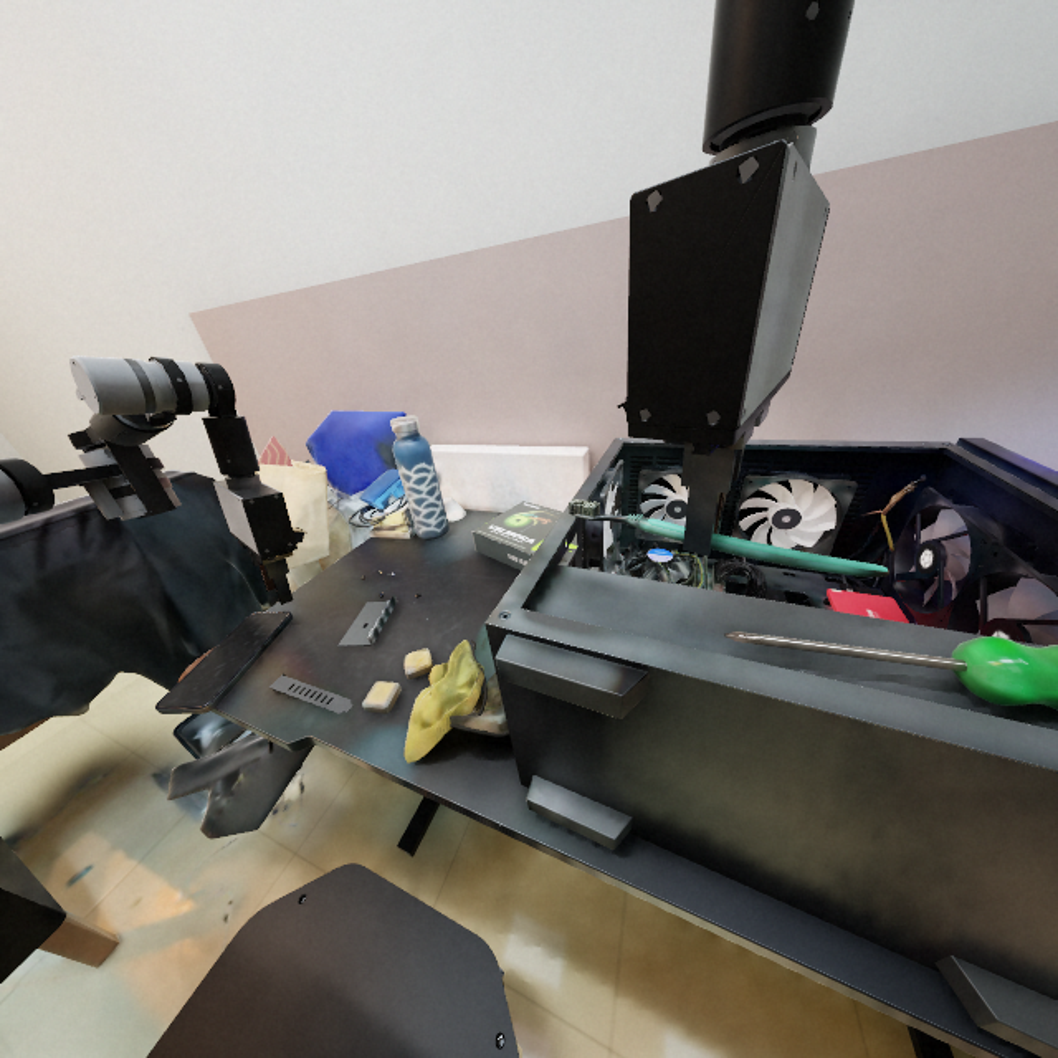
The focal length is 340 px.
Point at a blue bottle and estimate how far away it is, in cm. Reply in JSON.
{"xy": [424, 511], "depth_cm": 70.3}
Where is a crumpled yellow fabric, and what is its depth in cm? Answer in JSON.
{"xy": [452, 688], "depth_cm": 35.7}
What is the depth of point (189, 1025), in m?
0.492
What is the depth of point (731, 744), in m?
0.186
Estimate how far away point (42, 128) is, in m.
0.826
